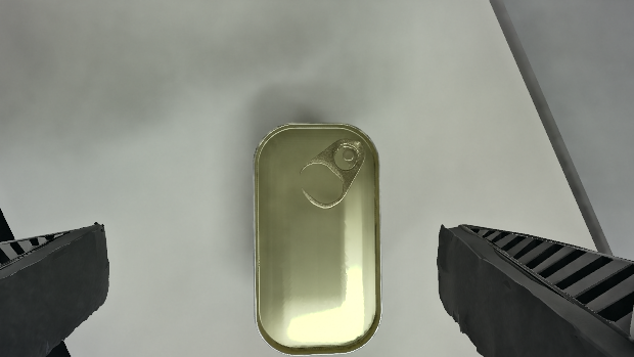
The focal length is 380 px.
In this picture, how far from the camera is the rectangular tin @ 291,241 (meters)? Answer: About 0.168 m.
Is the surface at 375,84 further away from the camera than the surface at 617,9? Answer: Yes.
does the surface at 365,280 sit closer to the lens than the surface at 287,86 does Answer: Yes.
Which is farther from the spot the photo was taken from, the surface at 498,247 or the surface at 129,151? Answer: The surface at 129,151.
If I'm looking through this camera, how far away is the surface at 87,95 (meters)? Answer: About 0.210 m.
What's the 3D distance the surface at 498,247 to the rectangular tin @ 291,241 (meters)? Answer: About 0.096 m.
